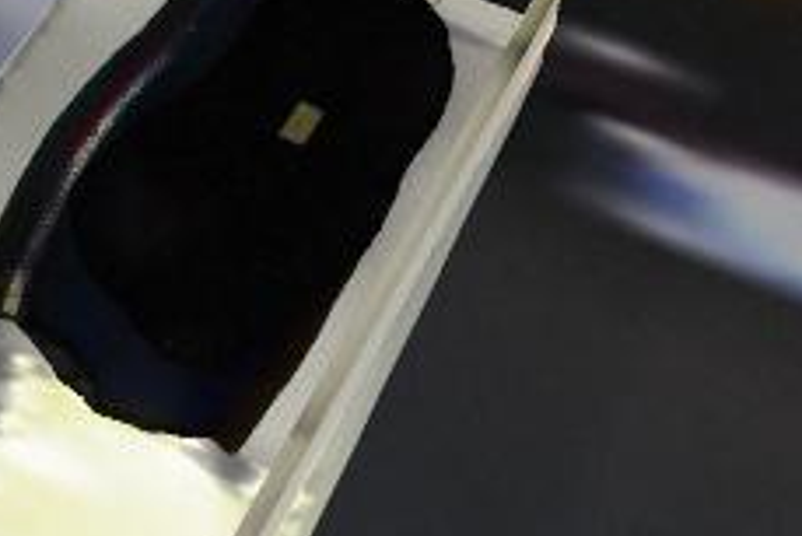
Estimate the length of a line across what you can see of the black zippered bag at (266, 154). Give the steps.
Actual size ≈ 13.5 cm
Edge pixels: (164, 98), (381, 218)
Apparent size = √((381 - 164)² + (218 - 98)²) = 248 px
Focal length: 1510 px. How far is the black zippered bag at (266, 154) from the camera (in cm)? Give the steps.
Depth = focal length · actual size / apparent size = 1510 · 13.5 / 248 = 82.2 cm
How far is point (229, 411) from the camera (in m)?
0.75
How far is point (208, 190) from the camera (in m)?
0.78
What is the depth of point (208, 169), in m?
0.79
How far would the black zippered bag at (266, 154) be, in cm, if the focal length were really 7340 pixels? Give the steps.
Depth = focal length · actual size / apparent size = 7340 · 13.5 / 248 = 399.6 cm
